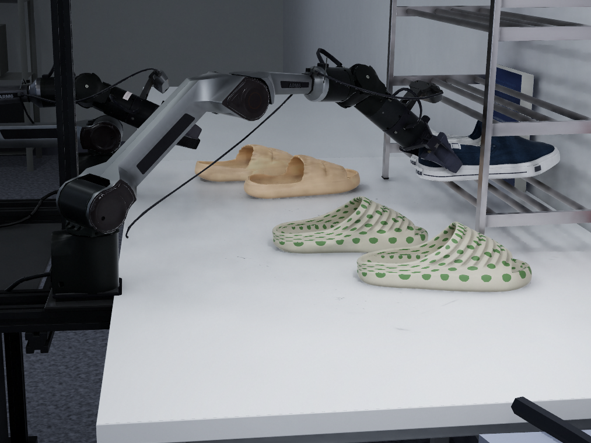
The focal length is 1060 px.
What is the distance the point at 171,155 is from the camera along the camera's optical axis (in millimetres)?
2502

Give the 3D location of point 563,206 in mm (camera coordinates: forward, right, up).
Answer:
(1961, 497, 28)

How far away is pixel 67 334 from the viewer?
137.07 inches

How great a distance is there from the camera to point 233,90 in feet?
5.090

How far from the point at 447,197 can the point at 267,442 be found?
1.018 m

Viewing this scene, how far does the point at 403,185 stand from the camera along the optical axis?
2198 mm

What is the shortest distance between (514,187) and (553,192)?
0.068m

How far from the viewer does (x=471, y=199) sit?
1.747m

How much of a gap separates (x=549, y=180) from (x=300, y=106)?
1395 mm

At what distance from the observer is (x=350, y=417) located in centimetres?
111.2

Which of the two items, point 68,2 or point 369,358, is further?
point 68,2

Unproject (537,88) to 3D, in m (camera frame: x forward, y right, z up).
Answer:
(2.088, 0.476, 0.261)

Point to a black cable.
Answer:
(28, 217)

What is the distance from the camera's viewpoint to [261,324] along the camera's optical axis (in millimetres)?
1368

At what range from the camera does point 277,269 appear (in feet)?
5.267

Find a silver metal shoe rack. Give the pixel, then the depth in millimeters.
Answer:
[518, 27], 1549 millimeters

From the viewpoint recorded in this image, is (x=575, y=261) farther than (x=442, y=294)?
Yes

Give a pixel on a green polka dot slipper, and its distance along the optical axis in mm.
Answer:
[473,253], 1505 mm

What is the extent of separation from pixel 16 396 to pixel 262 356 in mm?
1010
